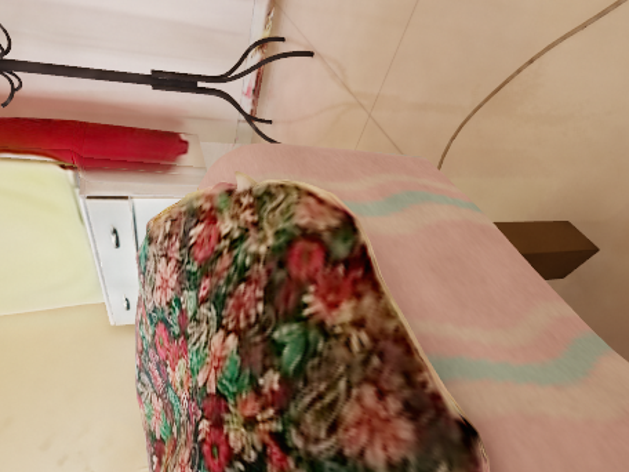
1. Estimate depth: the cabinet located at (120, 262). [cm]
From the viewpoint of this photo, the cabinet located at (120, 262) is 138.3cm away.
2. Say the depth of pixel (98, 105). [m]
In camera coordinates, pixel (98, 105) has a depth of 1.603m.
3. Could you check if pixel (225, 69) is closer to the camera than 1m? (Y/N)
N
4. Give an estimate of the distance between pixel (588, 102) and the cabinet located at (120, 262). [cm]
Between pixel (588, 102) and the cabinet located at (120, 262), the distance is 145.9cm.
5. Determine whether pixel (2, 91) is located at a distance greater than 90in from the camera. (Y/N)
N
